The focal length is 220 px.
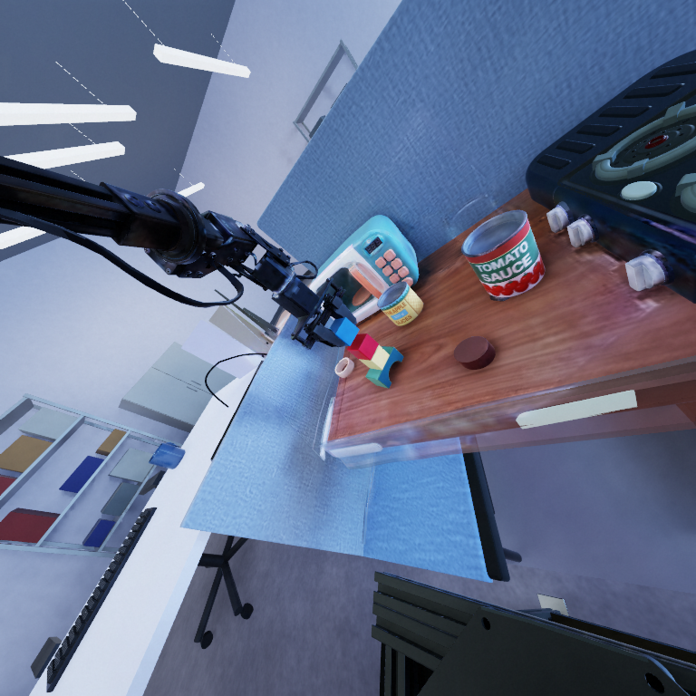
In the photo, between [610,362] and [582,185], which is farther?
[582,185]

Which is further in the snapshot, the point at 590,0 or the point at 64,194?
the point at 590,0

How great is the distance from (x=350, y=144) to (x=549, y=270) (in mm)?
375

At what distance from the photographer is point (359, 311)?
0.522 metres

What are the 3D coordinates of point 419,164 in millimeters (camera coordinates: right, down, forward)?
(127, -327, 389)

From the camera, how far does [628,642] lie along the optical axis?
1.196 feet

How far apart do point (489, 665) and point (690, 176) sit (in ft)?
1.244

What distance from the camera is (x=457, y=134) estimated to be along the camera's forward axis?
1.167 feet

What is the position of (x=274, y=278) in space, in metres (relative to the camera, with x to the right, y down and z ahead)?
(-0.085, -0.080, 0.251)

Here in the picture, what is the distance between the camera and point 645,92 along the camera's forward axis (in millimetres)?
265

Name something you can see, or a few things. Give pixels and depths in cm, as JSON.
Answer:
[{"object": "round block", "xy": [471, 353], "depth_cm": 26.2}, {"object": "computer keyboard", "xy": [65, 651], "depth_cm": 55.6}, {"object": "tomato sauce can", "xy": [497, 253], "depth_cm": 24.8}, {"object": "stove knob", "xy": [578, 238], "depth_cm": 25.1}, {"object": "blue cube", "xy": [346, 326], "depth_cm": 30.0}]

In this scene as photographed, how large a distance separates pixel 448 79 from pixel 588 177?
24.0 cm

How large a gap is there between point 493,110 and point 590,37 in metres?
0.108

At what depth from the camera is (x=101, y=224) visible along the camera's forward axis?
121 mm

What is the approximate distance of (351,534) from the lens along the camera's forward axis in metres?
0.490

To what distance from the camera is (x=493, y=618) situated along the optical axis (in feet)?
0.448

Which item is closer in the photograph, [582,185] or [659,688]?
[659,688]

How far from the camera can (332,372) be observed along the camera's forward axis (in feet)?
2.177
